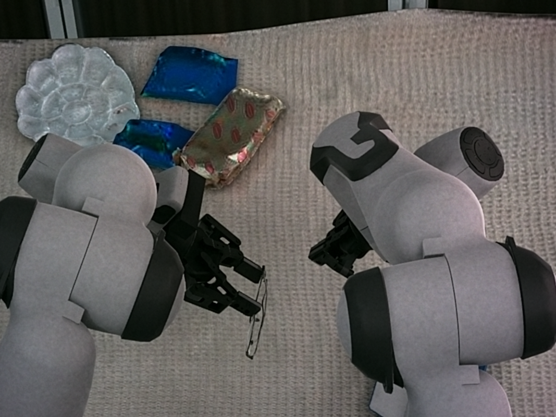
Depth of the gold snack packet at 252,120 from the viewer? [meters] Round it. -> 3.3
Depth of the surface at 9,12 from the viewer? [meters] Round it. -> 4.0
Depth of the surface at 196,235 from the viewer? [meters] Round it. -> 3.1
Depth of the blue packet at 177,67 from the viewer? [meters] Round it. -> 3.4
Depth of the surface at 253,376 from the viewer? [meters] Round it. -> 3.2
